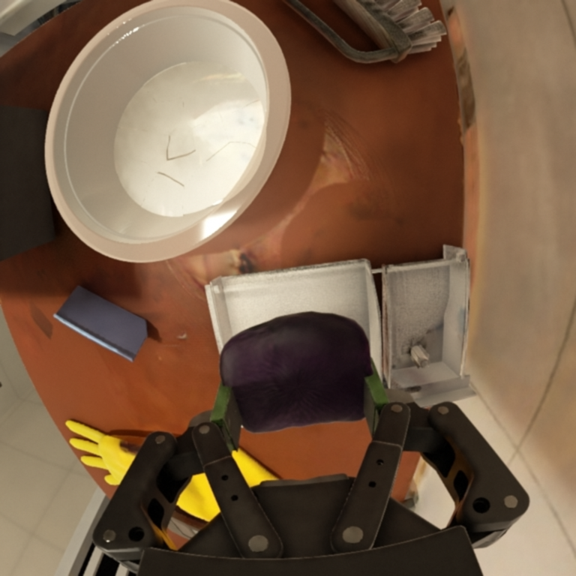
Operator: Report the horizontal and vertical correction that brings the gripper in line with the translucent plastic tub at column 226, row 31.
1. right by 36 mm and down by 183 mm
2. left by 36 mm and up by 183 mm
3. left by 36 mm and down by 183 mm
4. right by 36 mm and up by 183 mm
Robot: 2.
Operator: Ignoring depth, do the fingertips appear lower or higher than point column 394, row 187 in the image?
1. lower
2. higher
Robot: 1.
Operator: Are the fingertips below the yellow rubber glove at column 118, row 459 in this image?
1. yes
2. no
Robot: 2.
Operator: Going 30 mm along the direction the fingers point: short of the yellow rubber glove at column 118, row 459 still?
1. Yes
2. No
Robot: 1.
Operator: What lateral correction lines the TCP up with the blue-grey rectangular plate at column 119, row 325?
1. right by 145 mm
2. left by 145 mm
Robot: 2.
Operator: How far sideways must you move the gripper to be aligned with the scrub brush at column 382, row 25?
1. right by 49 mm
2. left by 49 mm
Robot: 1.
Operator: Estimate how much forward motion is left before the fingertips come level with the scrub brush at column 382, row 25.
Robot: 29 mm
